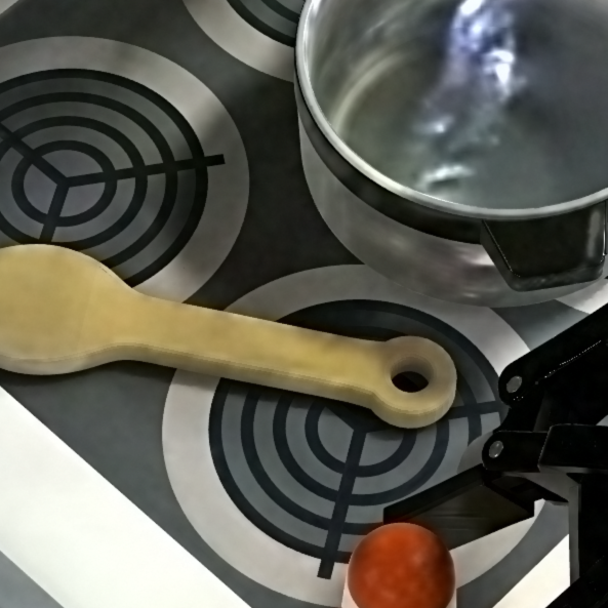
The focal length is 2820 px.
The z-distance from the camera to the wooden spoon near column 19, row 319 is 0.85 m.
The z-distance from the camera to the grey pot near column 477, row 107 is 0.90 m.
The z-distance from the camera to point column 404, row 406 is 0.83 m.
The z-distance from the camera to point column 76, row 352 is 0.84 m.
The z-distance from the camera to point column 541, row 57 is 0.91 m.
